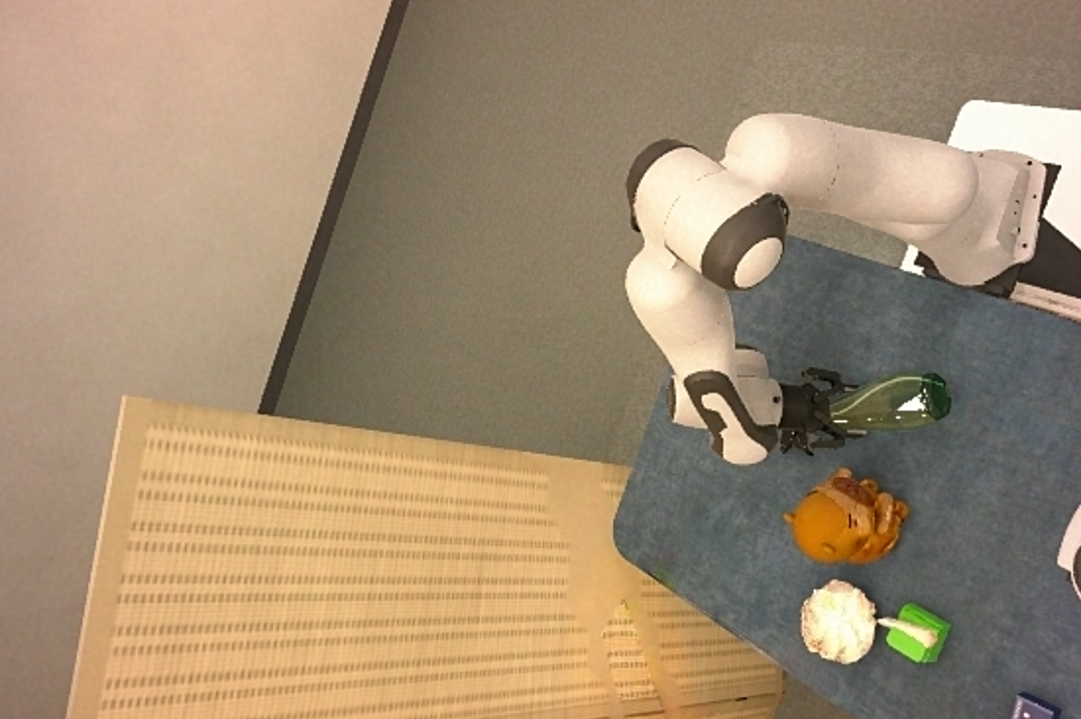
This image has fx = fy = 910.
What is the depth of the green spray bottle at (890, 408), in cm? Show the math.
Physical size ≈ 9.2 cm
Endpoints: (890, 373), (890, 431)
Size in pixels = 431 - 373 = 58 px
Distance from the camera = focal length × physical size / size in pixels = 910 × 9.2 / 58 = 144.3 cm
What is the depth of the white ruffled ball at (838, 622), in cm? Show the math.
Physical size ≈ 12.2 cm
Endpoints: (829, 659), (848, 583)
Size in pixels = √((848 - 829)² + (659 - 583)²) = 78 px
Distance from the camera = focal length × physical size / size in pixels = 910 × 12.2 / 78 = 142.3 cm
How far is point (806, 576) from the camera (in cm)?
156.4
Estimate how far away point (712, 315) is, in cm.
111.2
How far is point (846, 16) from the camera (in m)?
2.617
